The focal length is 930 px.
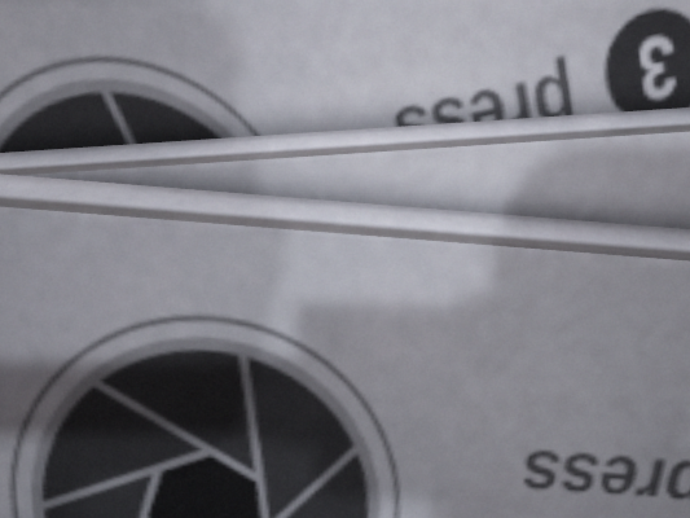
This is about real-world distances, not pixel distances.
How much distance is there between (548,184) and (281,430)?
0.033 metres

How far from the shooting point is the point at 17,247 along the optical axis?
3.09 inches

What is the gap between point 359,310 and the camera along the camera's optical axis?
0.264ft

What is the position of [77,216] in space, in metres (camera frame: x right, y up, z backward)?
(-0.022, 0.003, -0.077)

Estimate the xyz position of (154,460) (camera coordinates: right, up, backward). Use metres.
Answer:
(-0.018, -0.019, -0.087)

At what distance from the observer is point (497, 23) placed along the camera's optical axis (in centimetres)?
8.7

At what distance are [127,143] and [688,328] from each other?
55 mm

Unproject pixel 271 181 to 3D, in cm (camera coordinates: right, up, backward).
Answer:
(-0.7, 0.7, -8.5)

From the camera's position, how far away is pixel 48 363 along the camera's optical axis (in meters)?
0.083

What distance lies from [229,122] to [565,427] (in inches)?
1.69

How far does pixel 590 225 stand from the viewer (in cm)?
8.4

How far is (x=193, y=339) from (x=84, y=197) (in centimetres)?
1.5

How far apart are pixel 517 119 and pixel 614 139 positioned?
1.0 cm

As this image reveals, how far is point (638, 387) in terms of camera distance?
8.3cm

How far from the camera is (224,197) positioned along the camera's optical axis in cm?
8.3

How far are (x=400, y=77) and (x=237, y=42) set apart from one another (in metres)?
0.016

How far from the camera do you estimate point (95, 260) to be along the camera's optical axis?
0.079 metres

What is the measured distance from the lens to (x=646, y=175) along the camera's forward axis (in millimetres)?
84
